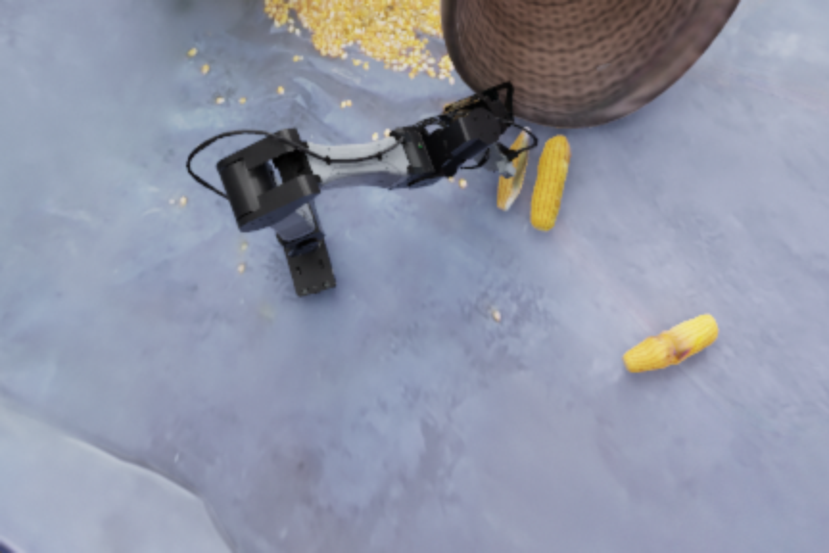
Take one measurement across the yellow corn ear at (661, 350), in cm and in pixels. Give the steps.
Real size ≈ 16.5 cm
Opposite edges: (625, 366), (717, 327)
Size in the image = √((717 - 625)² + (366 - 327)²) = 100 px
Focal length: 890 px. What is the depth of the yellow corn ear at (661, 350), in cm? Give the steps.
Distance from the camera = focal length · real size / size in the image = 890 · 16.5 / 100 = 146.8 cm
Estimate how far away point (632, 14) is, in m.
1.501
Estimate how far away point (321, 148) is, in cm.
115.7
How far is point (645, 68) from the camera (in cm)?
151.3
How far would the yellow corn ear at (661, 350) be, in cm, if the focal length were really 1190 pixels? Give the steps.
Distance from the camera = focal length · real size / size in the image = 1190 · 16.5 / 100 = 196.3 cm
